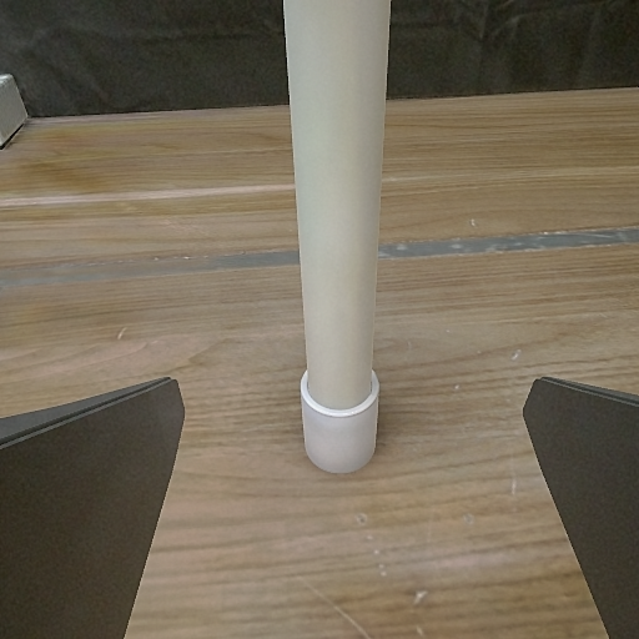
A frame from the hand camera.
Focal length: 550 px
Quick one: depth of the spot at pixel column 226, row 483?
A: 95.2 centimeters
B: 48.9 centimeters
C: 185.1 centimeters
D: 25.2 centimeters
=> D
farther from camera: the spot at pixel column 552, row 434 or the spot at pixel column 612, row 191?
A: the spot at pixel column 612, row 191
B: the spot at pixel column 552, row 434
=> A
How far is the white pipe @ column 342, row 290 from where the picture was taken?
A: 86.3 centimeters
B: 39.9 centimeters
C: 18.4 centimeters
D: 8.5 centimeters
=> C
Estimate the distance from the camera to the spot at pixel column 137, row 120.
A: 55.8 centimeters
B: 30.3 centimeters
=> A
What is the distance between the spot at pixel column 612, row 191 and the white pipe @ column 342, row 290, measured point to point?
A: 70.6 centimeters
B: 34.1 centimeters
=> B
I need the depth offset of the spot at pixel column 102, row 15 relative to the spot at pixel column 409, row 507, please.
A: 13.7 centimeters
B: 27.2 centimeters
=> B
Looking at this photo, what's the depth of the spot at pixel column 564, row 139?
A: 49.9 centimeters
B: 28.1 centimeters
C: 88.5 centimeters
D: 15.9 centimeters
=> A
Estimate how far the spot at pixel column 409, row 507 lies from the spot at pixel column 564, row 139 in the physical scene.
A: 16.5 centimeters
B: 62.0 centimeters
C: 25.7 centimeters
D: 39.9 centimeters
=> D
